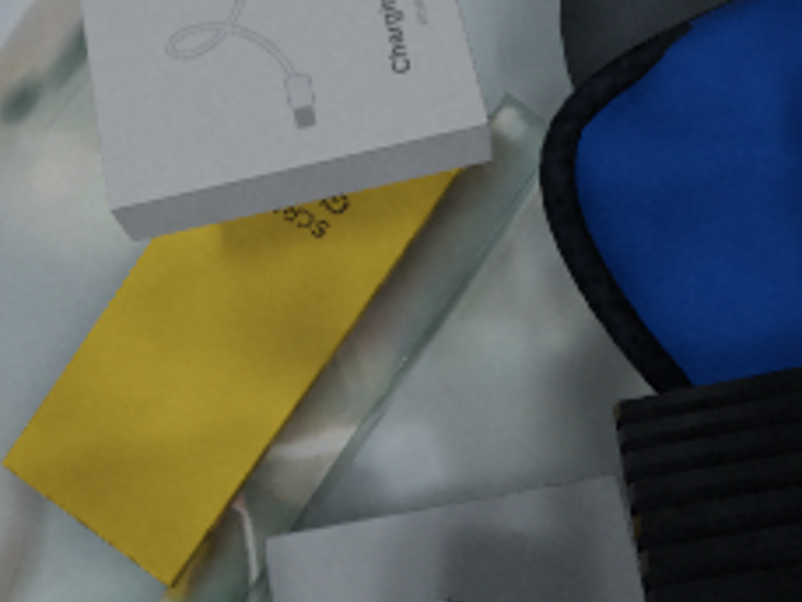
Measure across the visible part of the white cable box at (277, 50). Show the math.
Actual span ≈ 7.9 cm
Endpoints: (95, 96), (458, 6)
Span in pixels = √((458 - 95)² + (96 - 6)²) = 374 px
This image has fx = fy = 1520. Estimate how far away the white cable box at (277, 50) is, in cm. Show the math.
Distance = focal length · actual span / span in pixels = 1520 · 7.9 / 374 = 32.1 cm
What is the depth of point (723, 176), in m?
0.280
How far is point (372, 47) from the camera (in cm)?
31.6
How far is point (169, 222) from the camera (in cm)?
32.4
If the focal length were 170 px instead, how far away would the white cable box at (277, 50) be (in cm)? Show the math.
Distance = focal length · actual span / span in pixels = 170 · 7.9 / 374 = 3.6 cm
